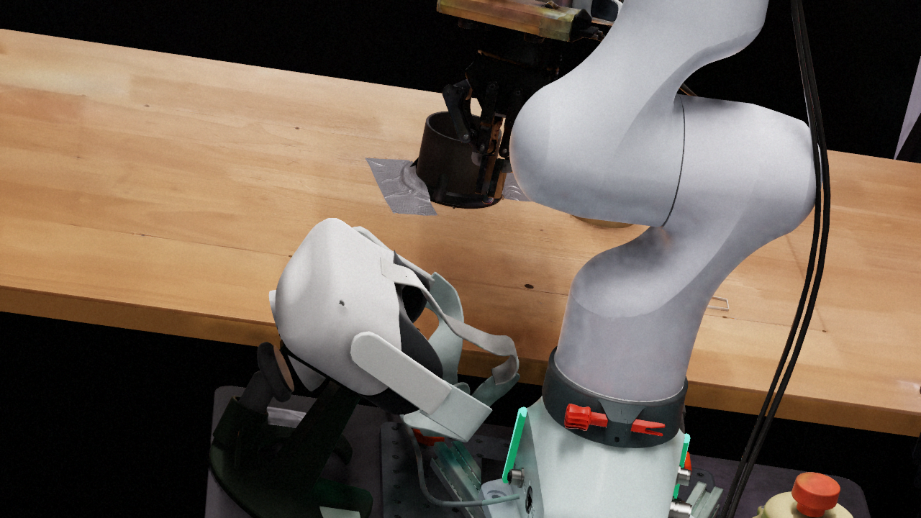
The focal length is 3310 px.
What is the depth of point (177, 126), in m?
3.426
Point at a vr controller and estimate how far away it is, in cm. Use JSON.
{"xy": [271, 373], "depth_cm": 286.0}
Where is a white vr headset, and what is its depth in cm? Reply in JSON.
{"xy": [339, 333], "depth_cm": 270.6}
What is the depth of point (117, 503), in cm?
415.2
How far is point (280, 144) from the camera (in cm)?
343.6
